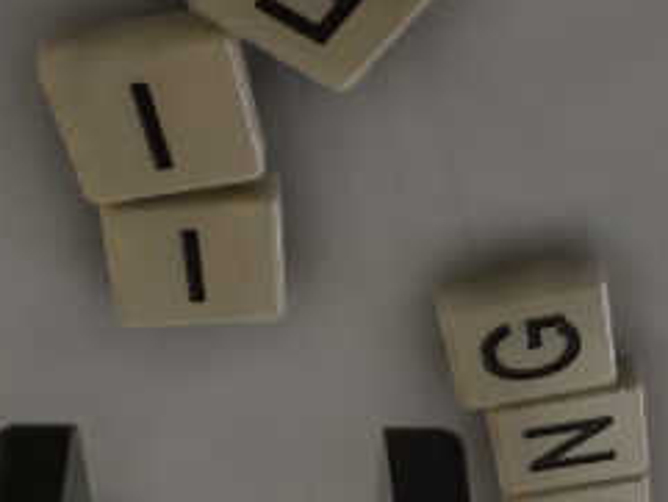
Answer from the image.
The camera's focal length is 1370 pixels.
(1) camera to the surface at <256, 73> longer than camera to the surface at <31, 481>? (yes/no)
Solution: yes
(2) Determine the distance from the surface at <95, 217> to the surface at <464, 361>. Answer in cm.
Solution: 4.7 cm
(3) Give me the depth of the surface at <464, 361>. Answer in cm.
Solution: 16.2 cm
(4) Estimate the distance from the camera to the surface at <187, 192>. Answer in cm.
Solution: 14.3 cm
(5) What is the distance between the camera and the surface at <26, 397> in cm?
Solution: 17.1 cm
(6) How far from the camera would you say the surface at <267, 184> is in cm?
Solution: 14.4 cm
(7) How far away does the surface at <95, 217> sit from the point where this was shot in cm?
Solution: 15.1 cm
